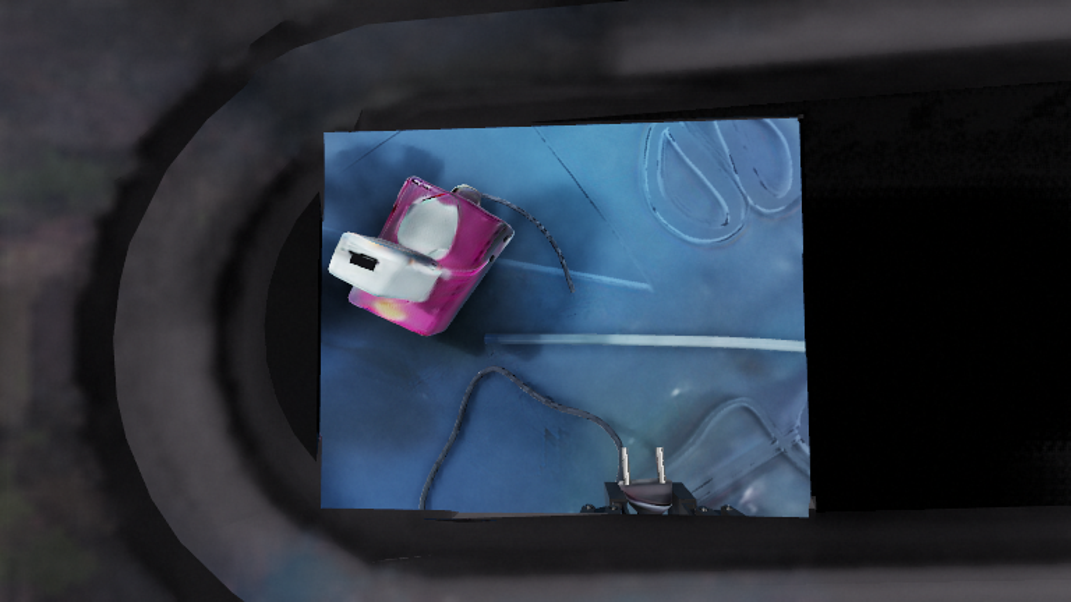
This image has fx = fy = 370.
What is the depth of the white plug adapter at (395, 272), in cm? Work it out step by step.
Actual span ≈ 5.7 cm
Edges: (335, 250), (430, 286)
Apparent span = √((430 - 335)² + (286 - 250)²) = 102 px
Depth = focal length × actual span / apparent span = 370 × 5.7 / 102 = 20.7 cm
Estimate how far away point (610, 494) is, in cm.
17.5
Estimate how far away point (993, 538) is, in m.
0.017
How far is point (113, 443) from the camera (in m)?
0.015
